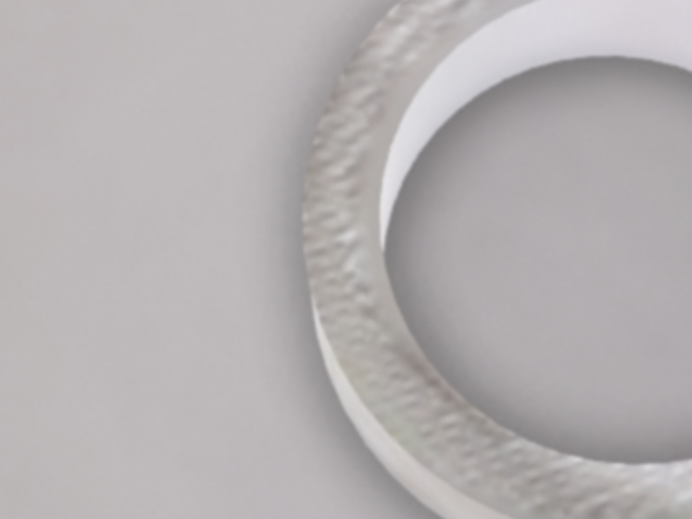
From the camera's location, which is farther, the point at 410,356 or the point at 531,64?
the point at 531,64

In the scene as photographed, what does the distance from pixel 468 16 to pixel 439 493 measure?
0.120ft

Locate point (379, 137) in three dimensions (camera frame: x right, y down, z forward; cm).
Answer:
(0.3, -0.9, 16.1)

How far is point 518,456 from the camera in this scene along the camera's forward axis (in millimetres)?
154

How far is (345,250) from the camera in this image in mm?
159

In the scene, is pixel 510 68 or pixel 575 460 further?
pixel 510 68

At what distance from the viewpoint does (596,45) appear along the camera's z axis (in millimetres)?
176

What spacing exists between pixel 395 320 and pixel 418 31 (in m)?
0.023

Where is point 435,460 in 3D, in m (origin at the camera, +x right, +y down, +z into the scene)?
(0.006, 0.015, 0.154)

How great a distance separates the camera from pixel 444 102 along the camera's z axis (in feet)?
0.565

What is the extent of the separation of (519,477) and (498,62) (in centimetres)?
3.7

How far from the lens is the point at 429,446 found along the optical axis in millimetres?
154

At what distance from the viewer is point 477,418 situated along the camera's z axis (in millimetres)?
155

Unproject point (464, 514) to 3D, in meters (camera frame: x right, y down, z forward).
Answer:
(0.009, 0.019, 0.160)

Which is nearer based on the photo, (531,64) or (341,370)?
(341,370)

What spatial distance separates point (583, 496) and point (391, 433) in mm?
15

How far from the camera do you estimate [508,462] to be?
6.05 inches

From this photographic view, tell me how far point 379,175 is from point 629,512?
0.031m

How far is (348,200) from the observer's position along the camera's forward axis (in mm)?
160

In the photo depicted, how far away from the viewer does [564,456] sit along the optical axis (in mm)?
154
